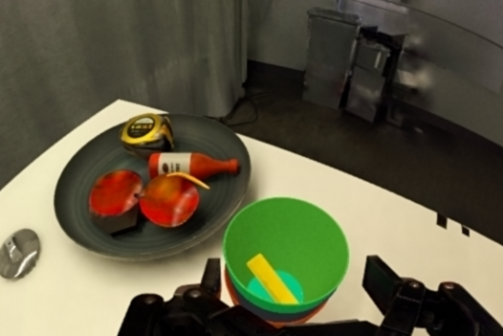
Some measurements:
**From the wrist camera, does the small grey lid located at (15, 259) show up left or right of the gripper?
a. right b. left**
b

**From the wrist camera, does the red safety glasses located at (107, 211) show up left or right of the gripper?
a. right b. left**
b

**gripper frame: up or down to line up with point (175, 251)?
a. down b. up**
a

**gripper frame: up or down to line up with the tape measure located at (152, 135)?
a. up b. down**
a

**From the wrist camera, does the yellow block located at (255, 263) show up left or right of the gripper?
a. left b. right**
a

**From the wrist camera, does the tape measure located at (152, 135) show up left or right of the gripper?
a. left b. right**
a

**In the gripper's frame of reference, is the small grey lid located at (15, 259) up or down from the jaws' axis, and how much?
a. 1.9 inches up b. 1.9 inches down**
b

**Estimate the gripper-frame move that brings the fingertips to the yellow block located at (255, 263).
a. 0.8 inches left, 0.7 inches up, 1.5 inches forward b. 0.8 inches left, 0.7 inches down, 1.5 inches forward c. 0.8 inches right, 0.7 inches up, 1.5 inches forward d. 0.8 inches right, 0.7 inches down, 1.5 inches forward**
b

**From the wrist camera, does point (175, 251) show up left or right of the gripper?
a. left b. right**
a

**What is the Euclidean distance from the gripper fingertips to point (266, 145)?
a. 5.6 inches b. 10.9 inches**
b

